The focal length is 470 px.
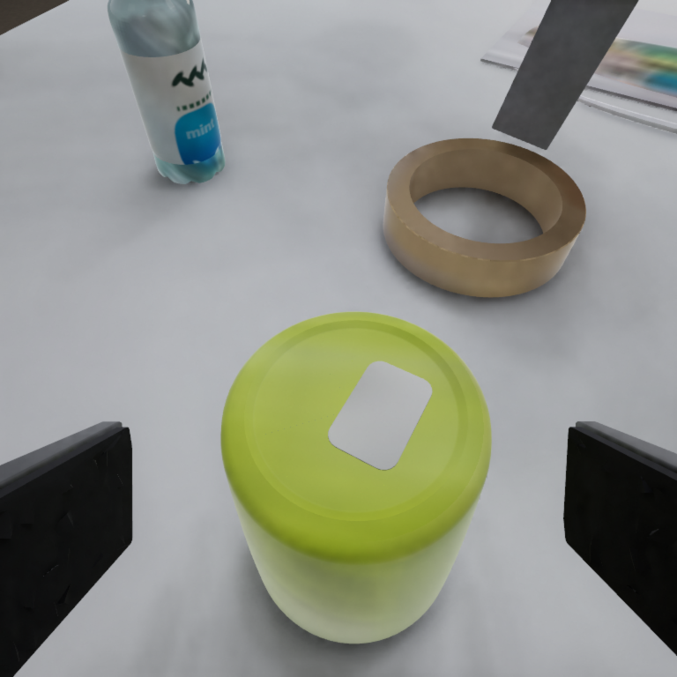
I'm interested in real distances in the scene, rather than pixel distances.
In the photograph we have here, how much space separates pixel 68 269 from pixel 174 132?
0.299ft

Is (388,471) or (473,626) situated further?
(473,626)

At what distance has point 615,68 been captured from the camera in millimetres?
354

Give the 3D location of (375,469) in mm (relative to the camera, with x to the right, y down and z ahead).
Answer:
(7, 24, 87)

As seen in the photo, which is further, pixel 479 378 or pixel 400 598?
pixel 479 378

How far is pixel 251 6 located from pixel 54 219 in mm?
312

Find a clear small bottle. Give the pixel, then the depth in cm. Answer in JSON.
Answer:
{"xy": [168, 79], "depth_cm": 23.2}

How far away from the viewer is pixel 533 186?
25.6 cm

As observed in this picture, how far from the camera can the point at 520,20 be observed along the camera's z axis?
1.371 ft

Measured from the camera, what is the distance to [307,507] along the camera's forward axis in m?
0.083

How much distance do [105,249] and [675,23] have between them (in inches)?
20.00

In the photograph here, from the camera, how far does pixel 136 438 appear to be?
0.607ft

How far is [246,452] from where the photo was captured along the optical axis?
89 mm

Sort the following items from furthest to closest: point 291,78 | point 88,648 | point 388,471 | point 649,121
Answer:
point 291,78, point 649,121, point 88,648, point 388,471

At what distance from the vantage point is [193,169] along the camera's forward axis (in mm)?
273

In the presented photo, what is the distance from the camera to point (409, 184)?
0.787ft

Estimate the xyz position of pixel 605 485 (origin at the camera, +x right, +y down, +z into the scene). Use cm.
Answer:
(4.6, 2.5, 8.1)

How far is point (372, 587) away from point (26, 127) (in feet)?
1.199
